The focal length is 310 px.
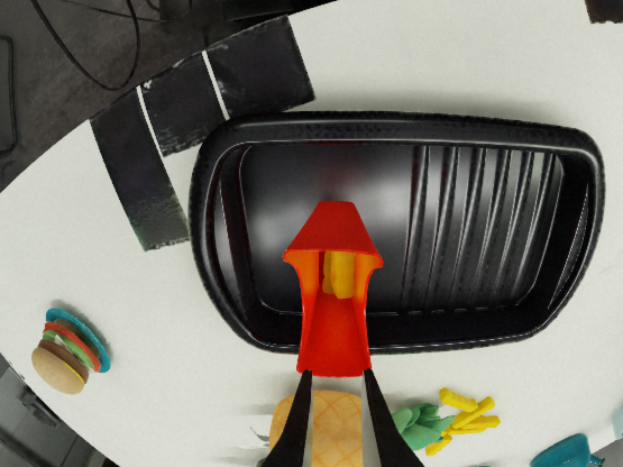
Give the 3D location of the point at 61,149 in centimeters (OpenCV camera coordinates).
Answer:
(-19.5, -6.0, 18.3)

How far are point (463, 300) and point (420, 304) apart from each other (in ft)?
0.10

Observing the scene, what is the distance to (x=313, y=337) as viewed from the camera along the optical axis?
16.6cm

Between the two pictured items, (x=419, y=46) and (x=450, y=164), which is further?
(x=450, y=164)

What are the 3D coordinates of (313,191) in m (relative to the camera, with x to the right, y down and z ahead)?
(0.001, -0.024, 0.176)

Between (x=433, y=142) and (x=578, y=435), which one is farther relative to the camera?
(x=578, y=435)

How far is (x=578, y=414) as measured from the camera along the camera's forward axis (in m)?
0.30

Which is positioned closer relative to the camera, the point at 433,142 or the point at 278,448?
the point at 278,448

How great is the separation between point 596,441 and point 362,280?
30.63 inches

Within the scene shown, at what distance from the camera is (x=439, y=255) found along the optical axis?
0.19 m

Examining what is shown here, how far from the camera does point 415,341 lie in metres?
0.19

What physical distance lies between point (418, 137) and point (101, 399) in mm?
527

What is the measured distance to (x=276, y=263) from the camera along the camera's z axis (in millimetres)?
201

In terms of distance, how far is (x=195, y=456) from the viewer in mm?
404

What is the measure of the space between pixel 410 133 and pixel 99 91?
4.041ft

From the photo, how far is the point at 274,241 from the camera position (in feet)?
0.64

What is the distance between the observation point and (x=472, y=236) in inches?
7.04
